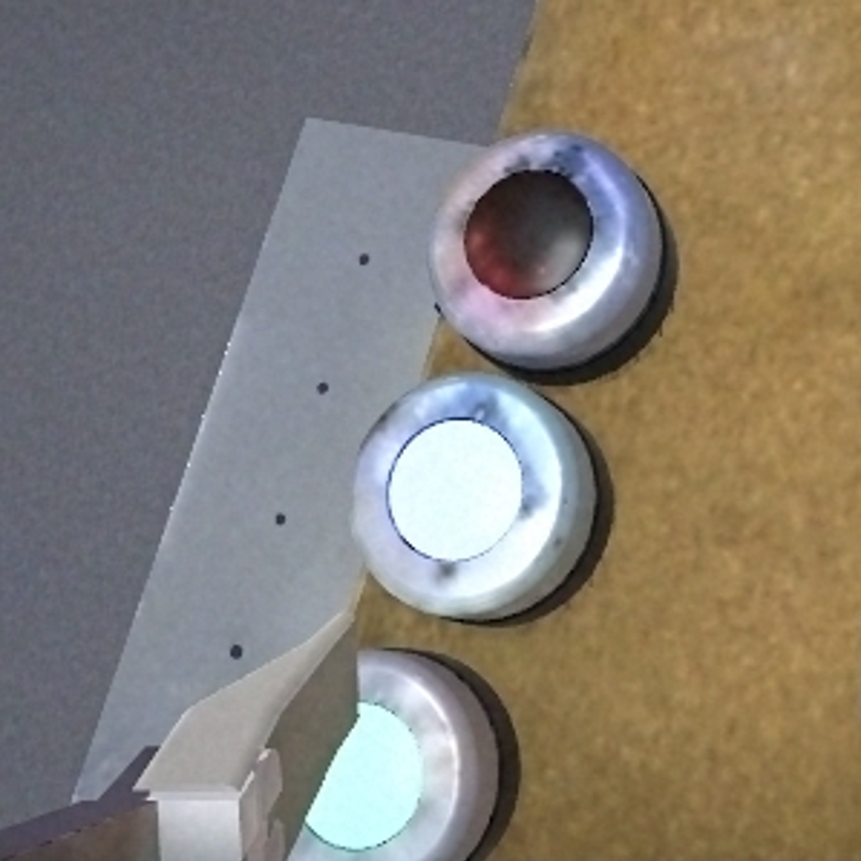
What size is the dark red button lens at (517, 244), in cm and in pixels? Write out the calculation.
Actual size ~ 3.7 cm
Endpoints: (481, 281), (575, 187)
Size in the image = sqrt((575 - 481)**2 + (281 - 187)**2) = 133 px
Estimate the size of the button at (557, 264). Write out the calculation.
Actual size ~ 7.5 cm
Endpoints: (472, 158), (633, 359)
Size in the image = sqrt((633 - 472)**2 + (359 - 158)**2) = 258 px
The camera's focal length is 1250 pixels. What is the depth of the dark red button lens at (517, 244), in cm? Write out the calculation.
Distance from the camera = focal length * actual size / size in the image = 1250 * 3.7 / 133 = 34.8 cm
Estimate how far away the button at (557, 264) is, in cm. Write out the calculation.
Distance from the camera = focal length * actual size / size in the image = 1250 * 7.5 / 258 = 36.3 cm
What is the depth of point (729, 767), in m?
0.35
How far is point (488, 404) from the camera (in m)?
0.35
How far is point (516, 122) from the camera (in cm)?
40.5
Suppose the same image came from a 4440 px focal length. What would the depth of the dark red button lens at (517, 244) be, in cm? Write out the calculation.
Distance from the camera = focal length * actual size / size in the image = 4440 * 3.7 / 133 = 123.5 cm
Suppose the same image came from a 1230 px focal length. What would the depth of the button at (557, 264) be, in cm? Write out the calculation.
Distance from the camera = focal length * actual size / size in the image = 1230 * 7.5 / 258 = 35.8 cm
